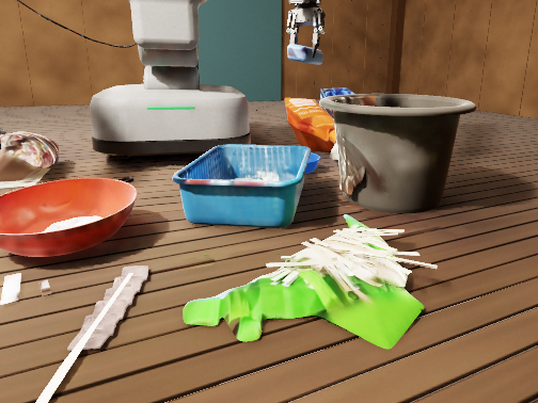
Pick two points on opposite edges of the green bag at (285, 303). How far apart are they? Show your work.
True size ≈ 35.5 cm
Edges: (200, 299), (422, 311)
Apparent size = √((422 − 200)² + (311 − 299)²) = 222 px
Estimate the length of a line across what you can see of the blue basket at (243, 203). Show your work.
True size ≈ 31.1 cm
Edges: (179, 184), (302, 187)
Apparent size = √((302 − 179)² + (187 − 184)²) = 123 px
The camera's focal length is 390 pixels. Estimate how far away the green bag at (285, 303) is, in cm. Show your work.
Depth = focal length × true size ÷ apparent size = 390 × 35.5 ÷ 222 = 62.4 cm
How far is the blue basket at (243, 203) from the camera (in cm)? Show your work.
Depth = focal length × true size ÷ apparent size = 390 × 31.1 ÷ 123 = 98.6 cm
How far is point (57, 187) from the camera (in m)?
0.942
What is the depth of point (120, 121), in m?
1.359
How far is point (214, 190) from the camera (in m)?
0.908
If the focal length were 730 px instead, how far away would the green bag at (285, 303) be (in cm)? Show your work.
Depth = focal length × true size ÷ apparent size = 730 × 35.5 ÷ 222 = 116.7 cm
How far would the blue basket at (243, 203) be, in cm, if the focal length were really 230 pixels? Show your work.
Depth = focal length × true size ÷ apparent size = 230 × 31.1 ÷ 123 = 58.2 cm
